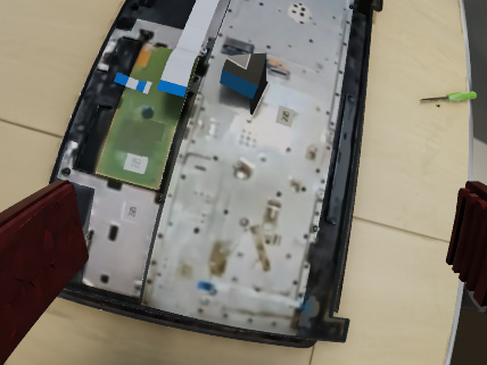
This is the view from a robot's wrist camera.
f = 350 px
### What's the lateral misalignment of the spot at (138, 131) relative to the jaws?
Options: right: 10 centimeters | left: 10 centimeters
left: 10 centimeters

### Is 10 centimeters more than the distance from the fingertips to the spot at (324, 167)?
Options: Yes | No
No

### Give me the depth of the spot at (138, 131).
Options: 50 centimeters | 25 centimeters
25 centimeters

### Horizontally speaking, is the spot at (297, 163) right of the tool tip?
Options: No | Yes
Yes

### If the gripper moves 10 centimeters in the direction it points, is it still short of the spot at (297, 163), or not?
Options: No | Yes
Yes

